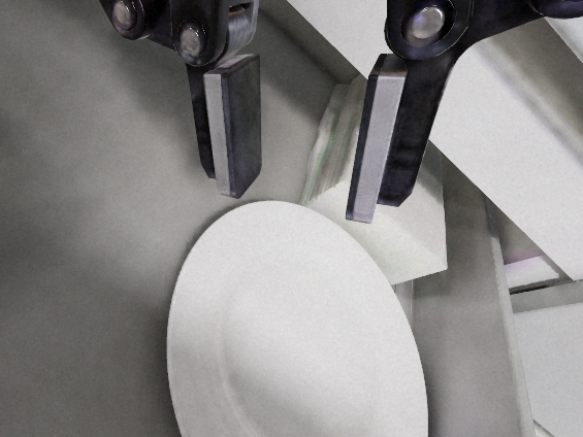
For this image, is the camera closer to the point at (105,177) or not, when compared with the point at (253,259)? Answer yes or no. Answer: Yes
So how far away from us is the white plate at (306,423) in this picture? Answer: Approximately 18.3 centimetres
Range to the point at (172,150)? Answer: Approximately 20.4 centimetres
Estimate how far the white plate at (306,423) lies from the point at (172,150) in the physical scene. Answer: Approximately 18.4 centimetres
